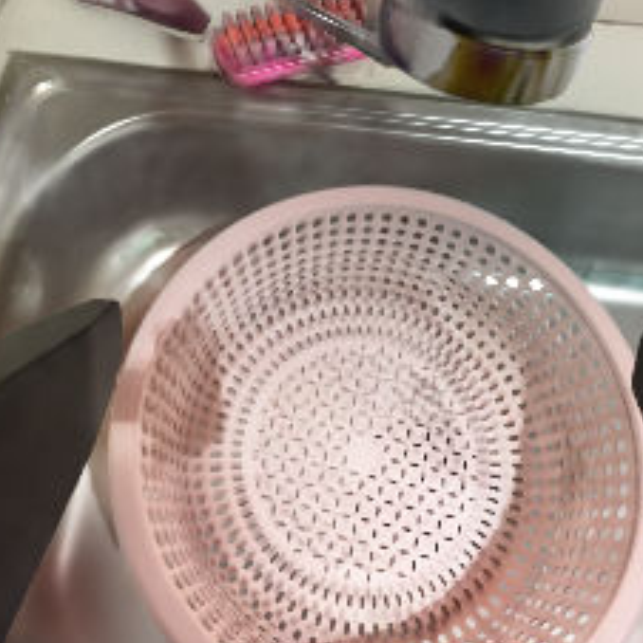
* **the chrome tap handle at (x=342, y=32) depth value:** 282 mm
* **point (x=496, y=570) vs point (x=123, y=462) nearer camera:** point (x=123, y=462)
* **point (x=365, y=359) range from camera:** 484 mm
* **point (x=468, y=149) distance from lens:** 413 mm
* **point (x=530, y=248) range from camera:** 404 mm
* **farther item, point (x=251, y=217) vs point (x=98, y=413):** point (x=251, y=217)
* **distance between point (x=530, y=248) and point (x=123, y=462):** 249 mm
